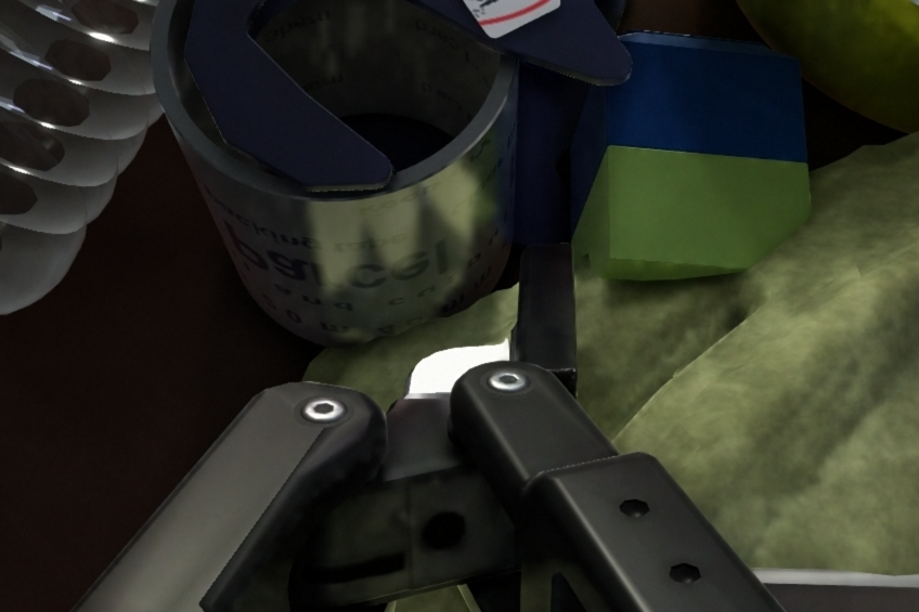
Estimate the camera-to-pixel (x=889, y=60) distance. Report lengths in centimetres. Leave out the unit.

19.7

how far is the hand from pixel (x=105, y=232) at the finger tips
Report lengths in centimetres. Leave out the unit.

11.5

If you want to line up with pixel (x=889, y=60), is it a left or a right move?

right

